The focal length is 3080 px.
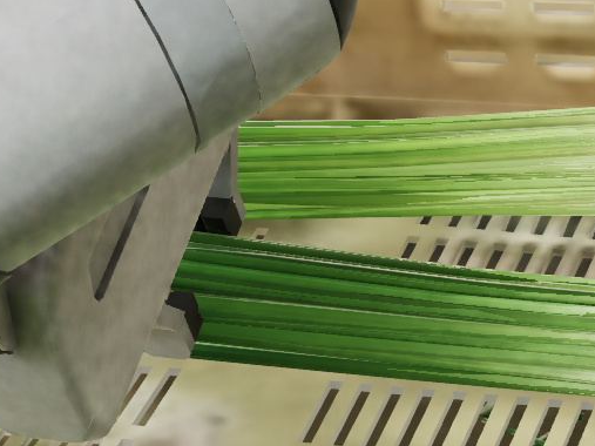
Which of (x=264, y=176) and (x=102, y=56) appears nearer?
(x=102, y=56)

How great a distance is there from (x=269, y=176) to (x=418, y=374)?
153 millimetres

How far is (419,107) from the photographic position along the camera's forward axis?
1.182m

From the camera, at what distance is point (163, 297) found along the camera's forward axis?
946 millimetres

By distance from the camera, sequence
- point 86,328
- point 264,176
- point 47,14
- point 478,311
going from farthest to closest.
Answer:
point 264,176 → point 478,311 → point 86,328 → point 47,14

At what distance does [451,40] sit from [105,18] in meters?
0.435

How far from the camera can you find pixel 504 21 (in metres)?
1.156

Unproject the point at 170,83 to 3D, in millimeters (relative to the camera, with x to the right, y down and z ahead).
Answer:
(-31, -34, 756)

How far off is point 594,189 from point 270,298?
16.7cm

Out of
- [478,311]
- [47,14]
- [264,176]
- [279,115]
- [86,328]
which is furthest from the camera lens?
[279,115]

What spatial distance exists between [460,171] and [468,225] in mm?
28

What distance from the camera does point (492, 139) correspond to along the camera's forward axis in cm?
109.7

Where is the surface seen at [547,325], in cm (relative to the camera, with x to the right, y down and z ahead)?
(7.7, 3.2, 95.3)

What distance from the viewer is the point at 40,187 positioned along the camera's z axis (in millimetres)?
752

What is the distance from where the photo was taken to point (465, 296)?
3.167ft

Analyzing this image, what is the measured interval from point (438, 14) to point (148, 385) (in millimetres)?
206

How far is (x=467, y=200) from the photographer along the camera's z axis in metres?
1.111

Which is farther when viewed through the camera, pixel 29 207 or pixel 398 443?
pixel 398 443

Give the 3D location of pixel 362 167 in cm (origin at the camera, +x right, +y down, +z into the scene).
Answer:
(2.3, -2.0, 110.5)

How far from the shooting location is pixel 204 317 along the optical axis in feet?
3.270

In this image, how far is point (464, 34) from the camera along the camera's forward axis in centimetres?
116.4

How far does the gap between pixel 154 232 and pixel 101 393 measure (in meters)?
0.055

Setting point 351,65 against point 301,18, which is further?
point 351,65
